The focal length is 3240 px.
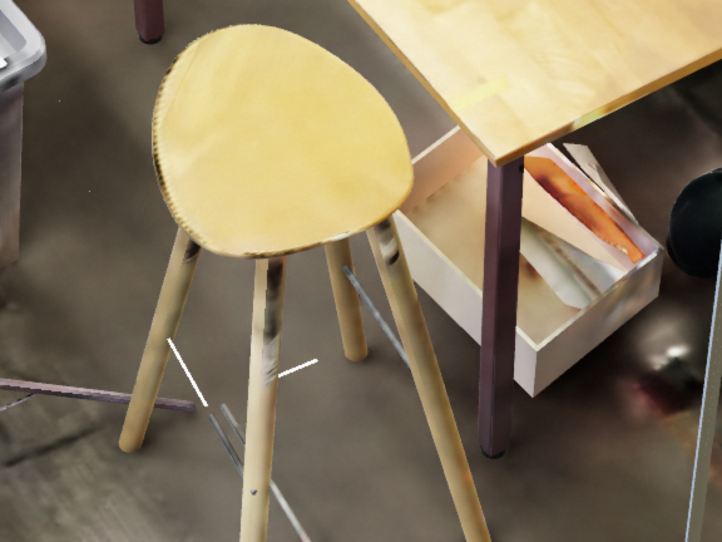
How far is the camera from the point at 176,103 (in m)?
4.50

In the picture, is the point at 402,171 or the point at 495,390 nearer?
the point at 402,171

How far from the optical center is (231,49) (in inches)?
178.74

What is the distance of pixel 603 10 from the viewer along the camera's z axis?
4.66 metres

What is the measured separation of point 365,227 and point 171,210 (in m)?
0.28

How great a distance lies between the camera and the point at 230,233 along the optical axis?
4365 millimetres

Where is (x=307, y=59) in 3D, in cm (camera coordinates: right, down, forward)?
(-7.5, -29.6, 454.4)

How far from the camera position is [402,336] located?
464.9 centimetres

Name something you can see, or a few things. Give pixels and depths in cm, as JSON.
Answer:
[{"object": "wooden stool", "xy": [240, 161], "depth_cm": 445.2}]

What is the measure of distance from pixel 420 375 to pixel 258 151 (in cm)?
45.9

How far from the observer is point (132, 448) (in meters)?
5.12

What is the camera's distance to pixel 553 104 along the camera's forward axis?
4.54 metres

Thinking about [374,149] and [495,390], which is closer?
[374,149]

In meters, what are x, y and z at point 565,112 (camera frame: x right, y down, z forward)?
(0.287, -0.222, 4.534)

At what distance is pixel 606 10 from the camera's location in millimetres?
4660

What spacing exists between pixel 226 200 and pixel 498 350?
0.66 m

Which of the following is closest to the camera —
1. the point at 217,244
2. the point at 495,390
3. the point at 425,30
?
the point at 217,244
